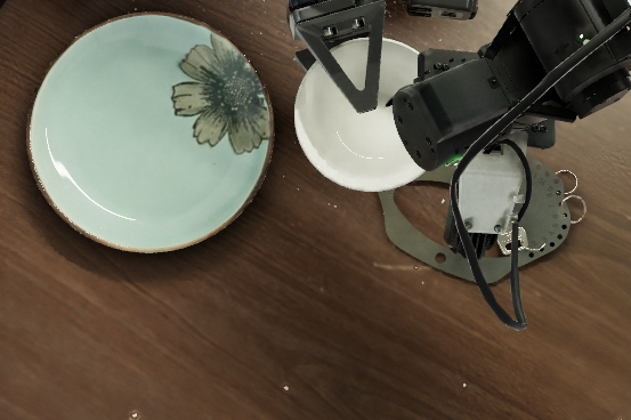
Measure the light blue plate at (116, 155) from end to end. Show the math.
Physical size ≈ 20.0 cm
Endpoints: (26, 131), (273, 131)
Apparent size = 273 - 26 = 247 px
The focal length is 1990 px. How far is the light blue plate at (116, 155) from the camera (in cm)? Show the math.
Depth = focal length * physical size / apparent size = 1990 * 20.0 / 247 = 161.1 cm
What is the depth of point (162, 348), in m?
1.605
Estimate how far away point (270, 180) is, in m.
1.637
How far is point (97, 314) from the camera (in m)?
1.608
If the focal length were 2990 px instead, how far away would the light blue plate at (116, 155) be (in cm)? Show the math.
Depth = focal length * physical size / apparent size = 2990 * 20.0 / 247 = 242.1 cm
